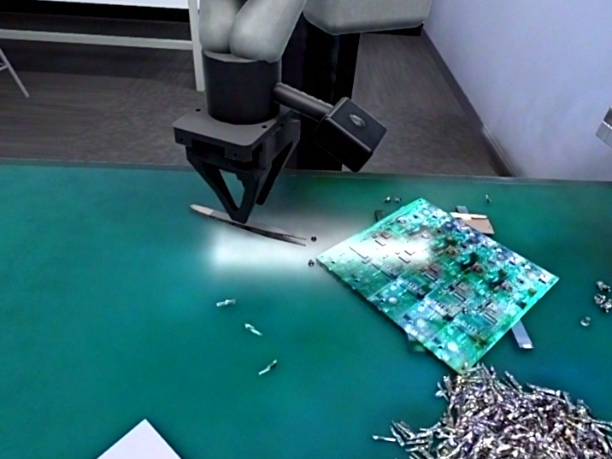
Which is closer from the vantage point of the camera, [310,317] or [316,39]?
[310,317]

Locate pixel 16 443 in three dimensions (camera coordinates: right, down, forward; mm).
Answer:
(-169, 125, 249)

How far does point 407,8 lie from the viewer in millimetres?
592

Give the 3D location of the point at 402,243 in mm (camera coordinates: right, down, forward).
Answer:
(87, 12, 401)

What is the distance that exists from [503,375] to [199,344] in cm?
21.4

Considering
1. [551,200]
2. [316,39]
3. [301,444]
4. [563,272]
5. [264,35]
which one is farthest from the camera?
[316,39]

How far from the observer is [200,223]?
0.413 metres

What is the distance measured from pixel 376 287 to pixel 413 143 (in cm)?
191.6

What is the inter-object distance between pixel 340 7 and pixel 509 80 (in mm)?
1702

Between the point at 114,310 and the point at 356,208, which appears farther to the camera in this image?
the point at 356,208

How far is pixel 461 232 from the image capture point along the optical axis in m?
0.418

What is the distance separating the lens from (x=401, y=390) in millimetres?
294

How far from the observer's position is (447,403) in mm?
288

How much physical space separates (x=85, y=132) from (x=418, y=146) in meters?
1.600

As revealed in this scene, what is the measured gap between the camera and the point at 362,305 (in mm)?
348

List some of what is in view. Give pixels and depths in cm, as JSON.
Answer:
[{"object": "green circuit board", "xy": [383, 255], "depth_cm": 38.7}, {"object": "tweezers", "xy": [264, 231], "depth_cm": 39.9}]

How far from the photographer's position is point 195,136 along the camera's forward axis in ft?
0.999

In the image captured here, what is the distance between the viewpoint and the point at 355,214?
1.443 feet
